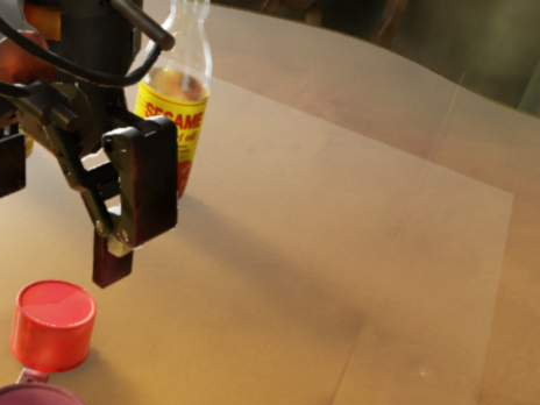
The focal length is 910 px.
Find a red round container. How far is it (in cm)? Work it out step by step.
Pixel: (57, 320)
Opposite edges: (12, 327), (90, 339)
Size in pixels = √((90 − 12)² + (339 − 327)²) = 79 px
Real size ≈ 4.8 cm
Depth = focal length × real size / size in pixels = 910 × 4.8 / 79 = 55.3 cm
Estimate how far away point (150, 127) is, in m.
0.403
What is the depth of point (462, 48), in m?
2.116
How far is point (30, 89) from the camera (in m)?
0.286
